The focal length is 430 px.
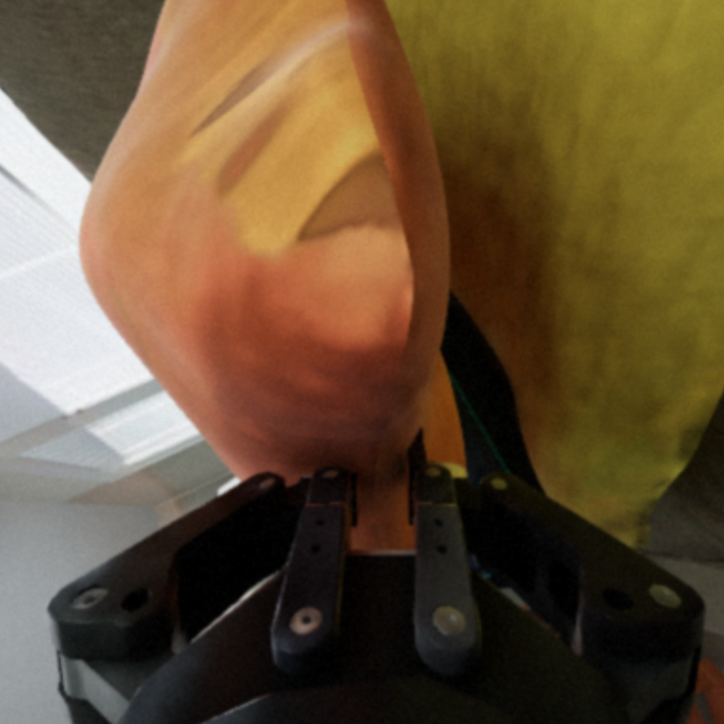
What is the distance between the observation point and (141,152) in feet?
0.379

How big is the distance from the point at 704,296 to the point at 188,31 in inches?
8.06

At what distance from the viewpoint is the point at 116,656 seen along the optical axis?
9.1 cm

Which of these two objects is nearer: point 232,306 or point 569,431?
point 232,306

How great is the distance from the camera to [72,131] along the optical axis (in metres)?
0.527

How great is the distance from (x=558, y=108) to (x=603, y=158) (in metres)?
0.034

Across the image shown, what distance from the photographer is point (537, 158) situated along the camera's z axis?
18.2 cm

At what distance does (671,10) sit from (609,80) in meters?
0.026

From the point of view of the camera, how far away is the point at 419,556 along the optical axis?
9.6 cm

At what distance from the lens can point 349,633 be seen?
8.6 cm

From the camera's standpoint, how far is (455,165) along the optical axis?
0.282m

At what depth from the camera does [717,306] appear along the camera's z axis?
0.137 meters

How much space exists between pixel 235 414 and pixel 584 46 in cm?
17.8

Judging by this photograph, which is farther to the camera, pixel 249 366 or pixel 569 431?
pixel 569 431

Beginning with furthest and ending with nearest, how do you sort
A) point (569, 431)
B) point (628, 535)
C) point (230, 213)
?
point (628, 535) → point (569, 431) → point (230, 213)

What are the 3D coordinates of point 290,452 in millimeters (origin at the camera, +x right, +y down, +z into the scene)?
(-20, 25, 135)

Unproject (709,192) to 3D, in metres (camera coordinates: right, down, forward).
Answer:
(0.113, -0.056, 0.124)
